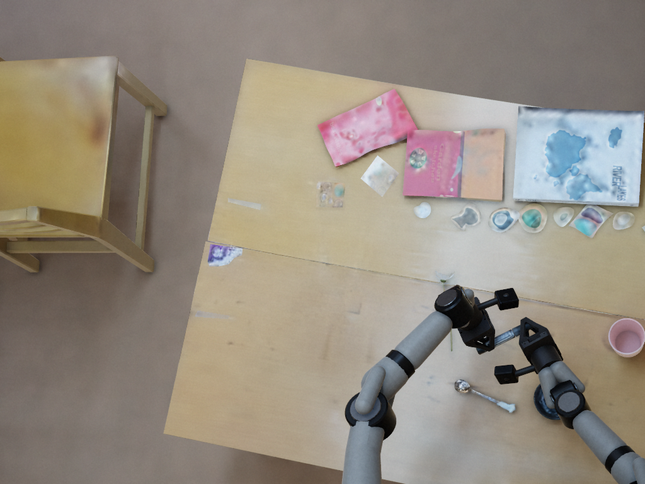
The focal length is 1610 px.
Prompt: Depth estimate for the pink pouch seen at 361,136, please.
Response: 3.71 m

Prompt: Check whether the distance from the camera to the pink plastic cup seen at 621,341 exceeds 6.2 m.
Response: no

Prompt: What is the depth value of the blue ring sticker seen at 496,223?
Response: 3.62 m

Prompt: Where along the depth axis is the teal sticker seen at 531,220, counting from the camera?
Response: 3.60 m

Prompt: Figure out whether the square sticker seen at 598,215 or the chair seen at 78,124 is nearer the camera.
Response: the square sticker

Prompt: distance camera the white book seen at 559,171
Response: 3.58 m

